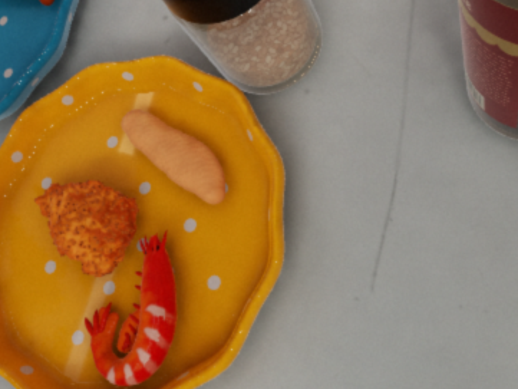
> Does the pale orange sausage located at 162,145 measure wider than 0.05 metres across? Reply YES or NO.
NO
> Estimate the real-world distance between the pale orange sausage located at 162,145 and the jar located at 273,56. Use a full sentence.
Taking depth into account, the pale orange sausage located at 162,145 and the jar located at 273,56 are 0.080 metres apart.
